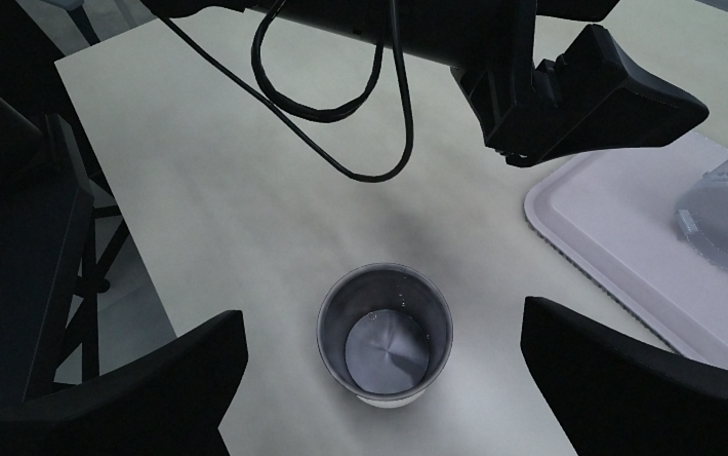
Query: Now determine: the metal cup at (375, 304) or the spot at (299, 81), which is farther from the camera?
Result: the spot at (299, 81)
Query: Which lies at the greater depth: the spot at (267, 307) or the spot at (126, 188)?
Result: the spot at (126, 188)
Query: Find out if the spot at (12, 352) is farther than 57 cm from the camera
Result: no
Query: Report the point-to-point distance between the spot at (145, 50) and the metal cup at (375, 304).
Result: 47.9 cm
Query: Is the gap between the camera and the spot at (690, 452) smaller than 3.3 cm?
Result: no
